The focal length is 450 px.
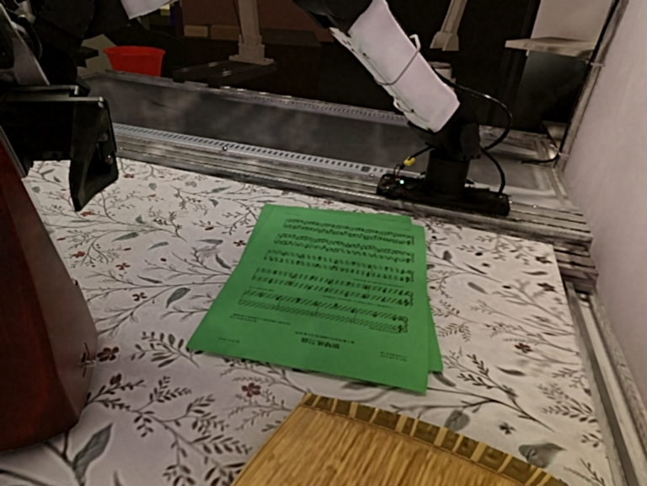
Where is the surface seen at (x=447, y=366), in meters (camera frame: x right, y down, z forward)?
(0.109, 0.108, 0.391)

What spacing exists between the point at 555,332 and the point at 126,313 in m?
0.416

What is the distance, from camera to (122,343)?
388 mm

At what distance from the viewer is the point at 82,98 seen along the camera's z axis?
13.00 inches

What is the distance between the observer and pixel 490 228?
67.3cm

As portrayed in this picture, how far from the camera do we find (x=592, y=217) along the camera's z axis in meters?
0.650

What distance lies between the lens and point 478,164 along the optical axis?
2.811 feet

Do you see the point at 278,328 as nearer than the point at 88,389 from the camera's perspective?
No

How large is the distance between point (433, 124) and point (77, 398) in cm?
50.2

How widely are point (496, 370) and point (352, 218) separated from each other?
11.50 inches

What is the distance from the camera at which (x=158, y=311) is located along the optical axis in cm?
42.7

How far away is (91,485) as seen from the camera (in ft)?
0.920

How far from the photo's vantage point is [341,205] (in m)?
0.660

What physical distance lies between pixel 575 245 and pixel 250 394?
0.524 meters

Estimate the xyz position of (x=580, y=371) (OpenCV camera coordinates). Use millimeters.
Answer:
(228, 114, 397)

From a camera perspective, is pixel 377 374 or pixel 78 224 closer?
pixel 377 374

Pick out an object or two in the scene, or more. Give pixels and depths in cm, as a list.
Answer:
- green sheet music [363, 326]: 42.4 cm

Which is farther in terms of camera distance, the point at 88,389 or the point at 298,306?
the point at 298,306
